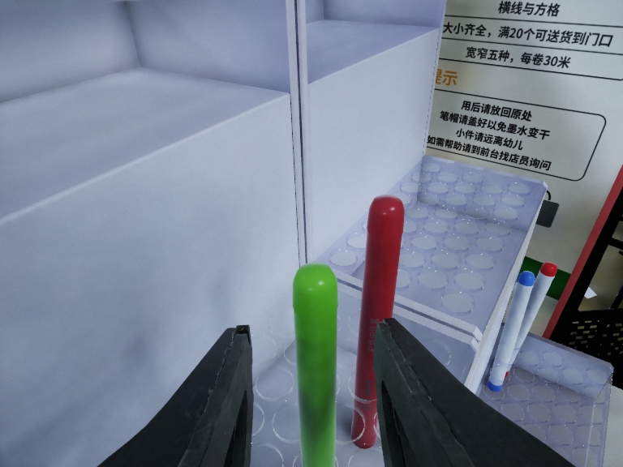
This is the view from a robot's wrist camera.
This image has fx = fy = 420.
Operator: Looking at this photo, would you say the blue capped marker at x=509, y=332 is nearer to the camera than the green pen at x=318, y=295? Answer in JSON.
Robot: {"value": false}
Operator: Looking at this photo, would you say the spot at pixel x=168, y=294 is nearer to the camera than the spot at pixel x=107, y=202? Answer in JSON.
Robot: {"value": false}
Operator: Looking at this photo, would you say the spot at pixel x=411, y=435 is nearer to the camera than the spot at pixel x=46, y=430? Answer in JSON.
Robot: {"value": true}
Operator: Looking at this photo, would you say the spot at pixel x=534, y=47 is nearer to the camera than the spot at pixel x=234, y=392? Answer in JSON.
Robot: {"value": false}
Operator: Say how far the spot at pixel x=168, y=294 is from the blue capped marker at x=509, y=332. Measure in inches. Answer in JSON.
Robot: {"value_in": 9.8}
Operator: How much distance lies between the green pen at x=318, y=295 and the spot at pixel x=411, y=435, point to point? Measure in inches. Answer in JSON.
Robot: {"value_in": 1.1}
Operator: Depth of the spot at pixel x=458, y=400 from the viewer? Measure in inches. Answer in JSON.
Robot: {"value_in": 2.5}
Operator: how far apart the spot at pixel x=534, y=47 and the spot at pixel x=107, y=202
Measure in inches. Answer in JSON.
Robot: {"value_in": 12.5}
